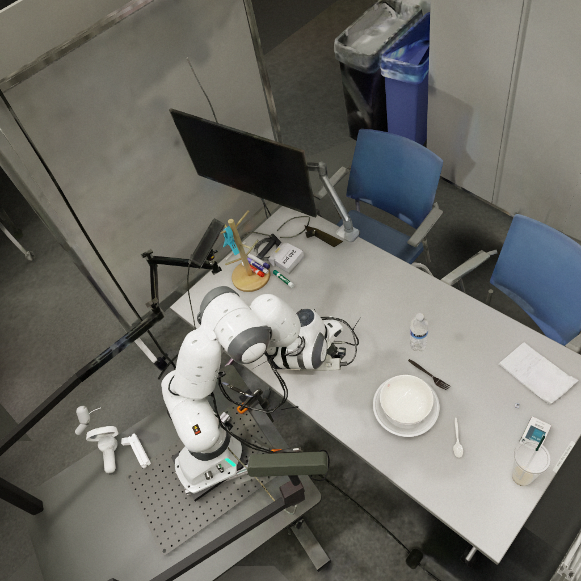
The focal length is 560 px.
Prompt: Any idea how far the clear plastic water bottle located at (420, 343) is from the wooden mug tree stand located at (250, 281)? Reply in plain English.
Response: The distance separating the clear plastic water bottle located at (420, 343) and the wooden mug tree stand located at (250, 281) is roughly 2.5 ft.

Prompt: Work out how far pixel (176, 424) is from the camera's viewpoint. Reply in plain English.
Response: The camera depth at pixel (176, 424) is 4.9 ft.

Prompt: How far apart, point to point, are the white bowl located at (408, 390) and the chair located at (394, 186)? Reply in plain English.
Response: The vector from the white bowl located at (408, 390) to the chair located at (394, 186) has a length of 3.7 ft.

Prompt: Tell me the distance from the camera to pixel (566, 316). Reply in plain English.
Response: Pixel (566, 316) appears at a camera distance of 7.0 ft.

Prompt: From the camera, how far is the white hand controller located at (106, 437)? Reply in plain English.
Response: Looking through the camera, the white hand controller located at (106, 437) is about 6.4 ft away.

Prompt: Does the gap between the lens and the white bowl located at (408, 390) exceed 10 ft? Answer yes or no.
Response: no

